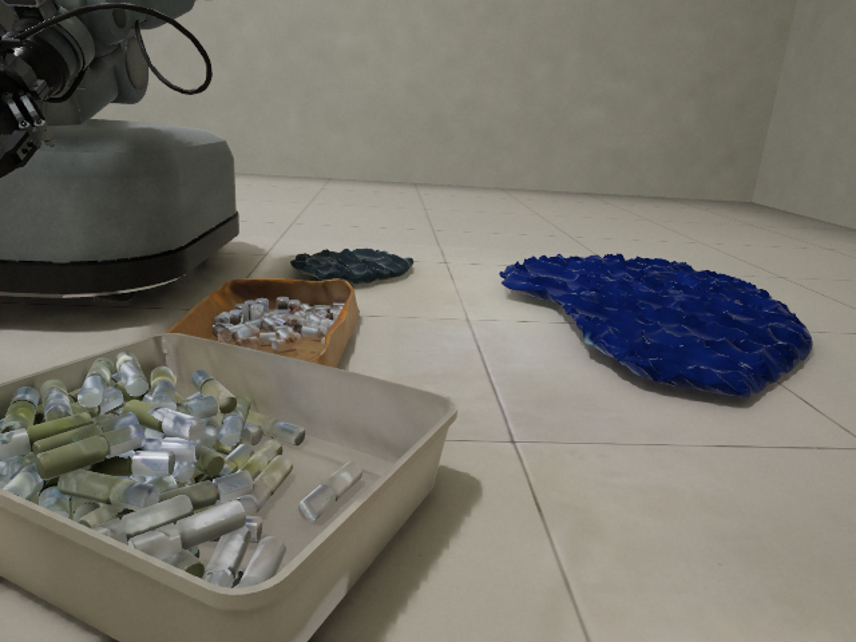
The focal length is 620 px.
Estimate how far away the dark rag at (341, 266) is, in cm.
129.8
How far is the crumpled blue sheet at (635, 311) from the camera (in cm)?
105.2
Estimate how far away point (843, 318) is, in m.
1.192
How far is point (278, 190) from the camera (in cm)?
244.2
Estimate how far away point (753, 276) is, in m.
1.499
